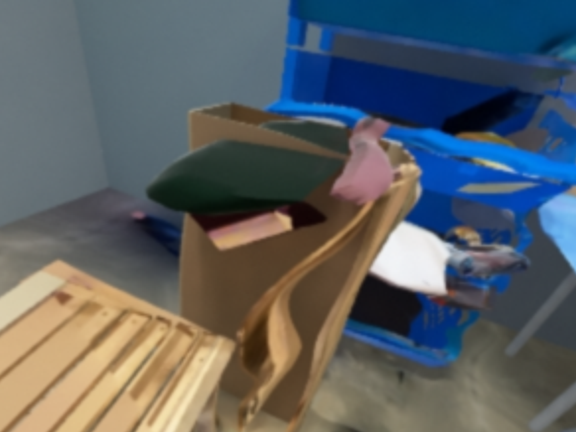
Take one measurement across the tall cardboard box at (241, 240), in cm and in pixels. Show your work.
Actual size ≈ 27.2 cm
Edge pixels: (146, 191), (354, 298)
Apparent size = √((354 − 146)² + (298 − 191)²) = 234 px
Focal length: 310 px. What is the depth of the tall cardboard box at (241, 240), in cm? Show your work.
Distance from the camera = focal length × actual size ÷ apparent size = 310 × 27.2 ÷ 234 = 36.0 cm
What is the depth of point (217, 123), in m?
0.409
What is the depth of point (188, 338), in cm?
45.4
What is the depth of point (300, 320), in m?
0.517
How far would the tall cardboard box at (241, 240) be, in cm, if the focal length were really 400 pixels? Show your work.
Distance from the camera = focal length × actual size ÷ apparent size = 400 × 27.2 ÷ 234 = 46.5 cm
